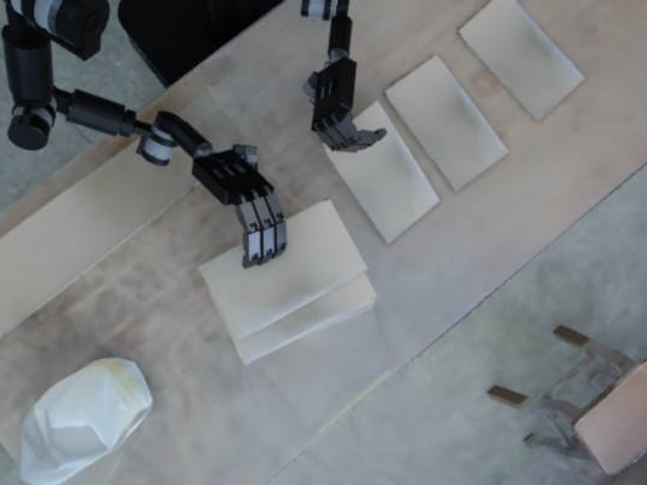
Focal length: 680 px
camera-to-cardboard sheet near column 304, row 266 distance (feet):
4.7
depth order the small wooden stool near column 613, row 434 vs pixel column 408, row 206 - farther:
small wooden stool near column 613, row 434
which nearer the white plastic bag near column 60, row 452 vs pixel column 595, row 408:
white plastic bag near column 60, row 452
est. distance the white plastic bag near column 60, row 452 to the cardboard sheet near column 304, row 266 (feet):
2.3
